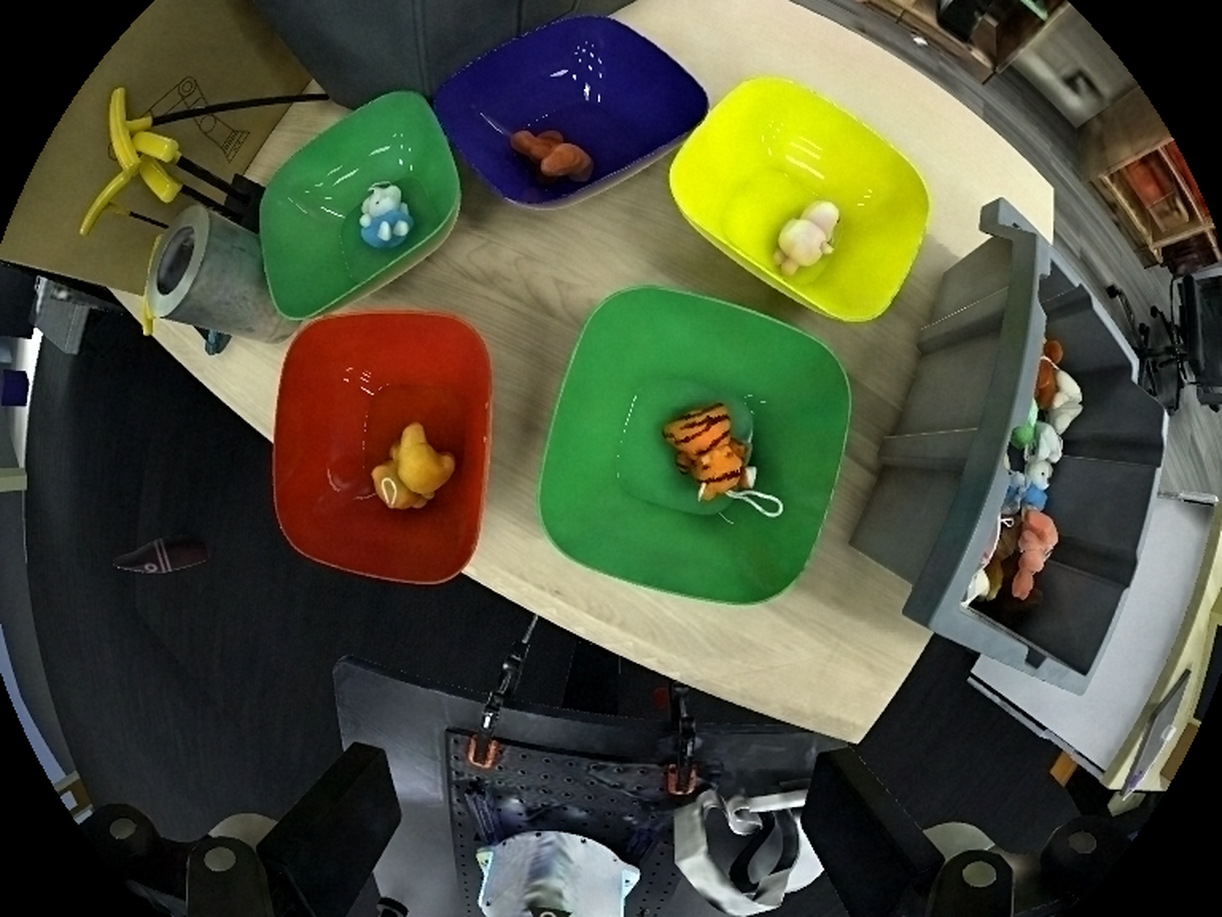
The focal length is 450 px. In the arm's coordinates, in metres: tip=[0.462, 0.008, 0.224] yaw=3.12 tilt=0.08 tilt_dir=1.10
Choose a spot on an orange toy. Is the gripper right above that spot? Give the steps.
Orange toy: at (700, 437)
Spot straight below the gripper: (619, 536)
Error right in the image: about 0.059 m
Error up in the image: about 0.074 m
Image right, in the arm's axes = (cos(yaw), sin(yaw)) = (cos(3.12), sin(3.12)) = (-1.000, 0.022)
Image up, in the arm's axes = (-sin(yaw), cos(yaw)) = (-0.022, -1.000)
Move = error right * image right + error up * image up = 0.059 * (-1.000, 0.022) + 0.074 * (-0.022, -1.000) = (-0.061, -0.073) m
Target = tip + move = (0.462, 0.008) + (-0.061, -0.073) = (0.401, -0.065) m
Distance to move = sqrt((-0.061)^2 + (-0.073)^2) = 0.095 m
Lined up (within 0.02 m)? 0.095 >= 0.02, so no
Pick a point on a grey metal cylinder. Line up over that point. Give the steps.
Grey metal cylinder: at (228, 268)
Spot straight below the gripper: (619, 536)
Error right in the image: about -0.322 m
Error up in the image: about 0.218 m
Image right, in the arm's axes = (cos(yaw), sin(yaw)) = (cos(3.12), sin(3.12)) = (-1.000, 0.022)
Image up, in the arm's axes = (-sin(yaw), cos(yaw)) = (-0.022, -1.000)
Move = error right * image right + error up * image up = -0.322 * (-1.000, 0.022) + 0.218 * (-0.022, -1.000) = (0.317, -0.225) m
Target = tip + move = (0.462, 0.008) + (0.317, -0.225) = (0.779, -0.217) m
Distance to move = sqrt(0.317^2 + (-0.225)^2) = 0.389 m
Lined up before the move (within 0.02 m)? 0.389 >= 0.02, so no
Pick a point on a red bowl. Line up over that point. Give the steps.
Red bowl: at (369, 373)
Spot straight below the gripper: (619, 536)
Error right in the image: about -0.224 m
Error up in the image: about 0.133 m
Image right, in the arm's axes = (cos(yaw), sin(yaw)) = (cos(3.12), sin(3.12)) = (-1.000, 0.022)
Image up, in the arm's axes = (-sin(yaw), cos(yaw)) = (-0.022, -1.000)
Move = error right * image right + error up * image up = -0.224 * (-1.000, 0.022) + 0.133 * (-0.022, -1.000) = (0.221, -0.138) m
Target = tip + move = (0.462, 0.008) + (0.221, -0.138) = (0.683, -0.130) m
Distance to move = sqrt(0.221^2 + (-0.138)^2) = 0.261 m
Lined up before the move (within 0.02 m)? 0.261 >= 0.02, so no
